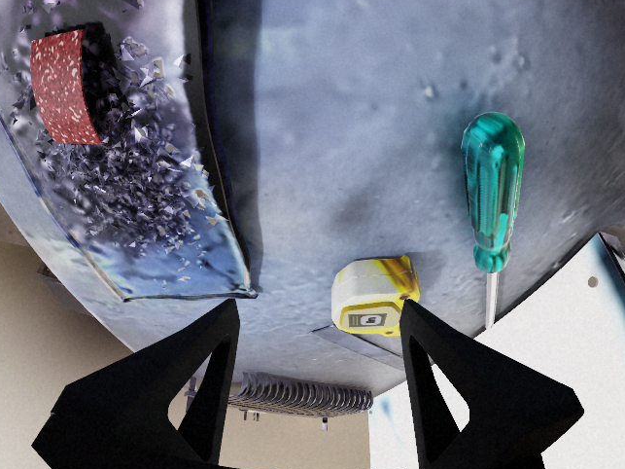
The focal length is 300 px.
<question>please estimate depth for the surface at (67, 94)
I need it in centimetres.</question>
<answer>6.7 cm</answer>
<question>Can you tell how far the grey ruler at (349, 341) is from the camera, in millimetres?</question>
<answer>255 mm</answer>
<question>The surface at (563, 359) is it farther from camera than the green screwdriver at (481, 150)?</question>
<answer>Yep</answer>
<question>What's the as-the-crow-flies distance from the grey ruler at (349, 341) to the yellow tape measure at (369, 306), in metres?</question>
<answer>0.118 m</answer>
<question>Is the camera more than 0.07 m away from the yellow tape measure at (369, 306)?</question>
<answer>Yep</answer>
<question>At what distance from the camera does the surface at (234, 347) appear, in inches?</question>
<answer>4.3 in</answer>
